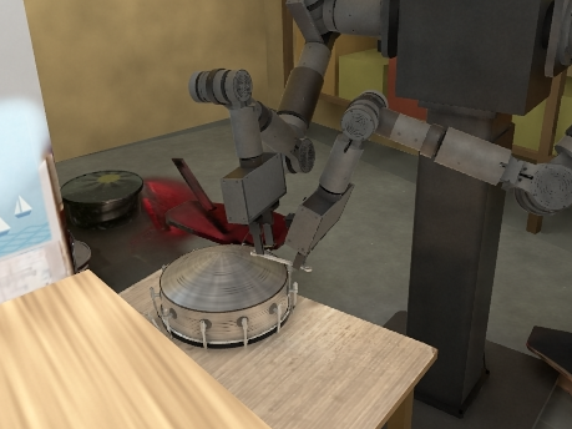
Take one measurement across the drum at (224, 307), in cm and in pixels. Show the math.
Physical size ≈ 22.7 cm
Opposite edges: (220, 244), (227, 348)
Size in the image = √((227 − 220)² + (348 − 244)²) = 104 px
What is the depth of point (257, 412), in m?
1.077
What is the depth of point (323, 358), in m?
1.200
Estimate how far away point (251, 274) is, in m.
1.267
